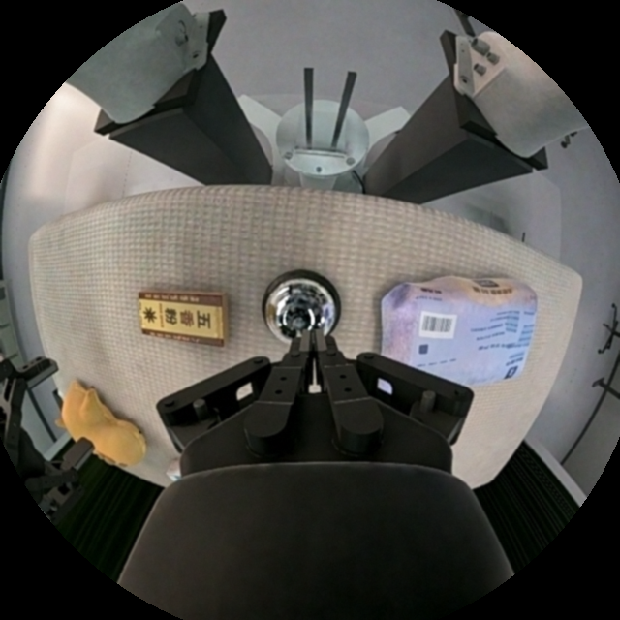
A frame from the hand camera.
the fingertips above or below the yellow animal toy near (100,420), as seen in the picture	above
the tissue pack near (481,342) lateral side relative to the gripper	right
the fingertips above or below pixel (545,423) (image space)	above
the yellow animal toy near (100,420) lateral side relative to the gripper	left
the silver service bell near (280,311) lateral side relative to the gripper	left
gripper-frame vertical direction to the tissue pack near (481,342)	down
